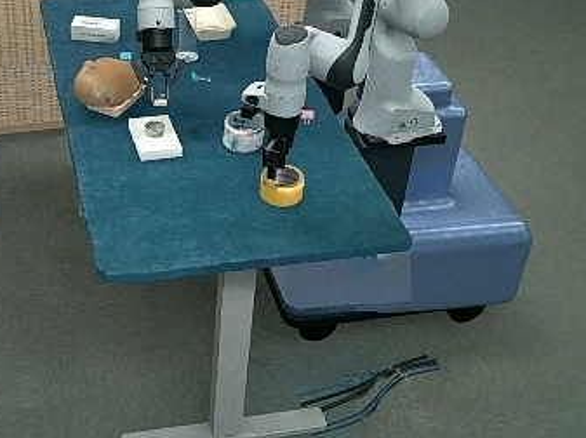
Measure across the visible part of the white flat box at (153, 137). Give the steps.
Real size: about 10.2 cm
Opposite edges: (134, 140), (175, 135)
Apparent size = sqrt((175 - 134)^2 + (140 - 135)^2) = 41 px
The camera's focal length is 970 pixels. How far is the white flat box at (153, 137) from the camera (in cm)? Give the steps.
Depth = focal length * real size / apparent size = 970 * 10.2 / 41 = 241.3 cm
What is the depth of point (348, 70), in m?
1.977
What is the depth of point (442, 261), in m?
2.738
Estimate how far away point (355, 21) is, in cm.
197.4
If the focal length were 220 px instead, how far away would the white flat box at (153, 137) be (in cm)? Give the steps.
Depth = focal length * real size / apparent size = 220 * 10.2 / 41 = 54.7 cm
